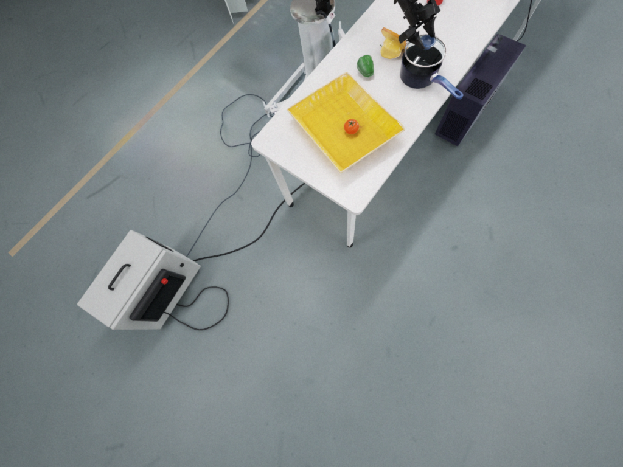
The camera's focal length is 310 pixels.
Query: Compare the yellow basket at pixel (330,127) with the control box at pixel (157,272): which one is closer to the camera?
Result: The yellow basket.
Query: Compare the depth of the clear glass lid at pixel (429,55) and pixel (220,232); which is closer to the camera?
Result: The clear glass lid at pixel (429,55).
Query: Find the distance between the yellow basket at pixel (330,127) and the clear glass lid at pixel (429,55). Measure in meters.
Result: About 0.48m.
